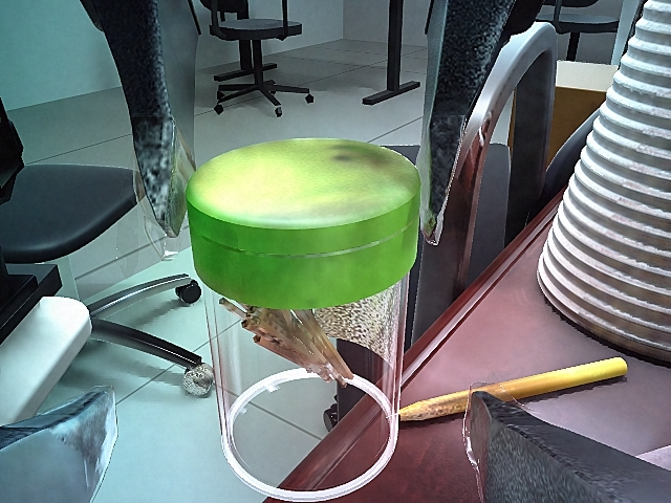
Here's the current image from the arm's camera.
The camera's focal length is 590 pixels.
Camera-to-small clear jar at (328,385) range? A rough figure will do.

Approximately 12 cm.

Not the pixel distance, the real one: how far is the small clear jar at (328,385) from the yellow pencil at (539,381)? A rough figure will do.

Approximately 21 cm.

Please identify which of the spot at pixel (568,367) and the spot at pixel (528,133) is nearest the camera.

The spot at pixel (568,367).

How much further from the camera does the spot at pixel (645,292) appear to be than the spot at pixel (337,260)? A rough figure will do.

Approximately 21 cm.

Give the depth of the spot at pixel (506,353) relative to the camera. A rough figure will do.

Approximately 33 cm.

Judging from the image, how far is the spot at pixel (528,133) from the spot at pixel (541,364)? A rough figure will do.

Approximately 27 cm.

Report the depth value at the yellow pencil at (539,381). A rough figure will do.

Approximately 30 cm.

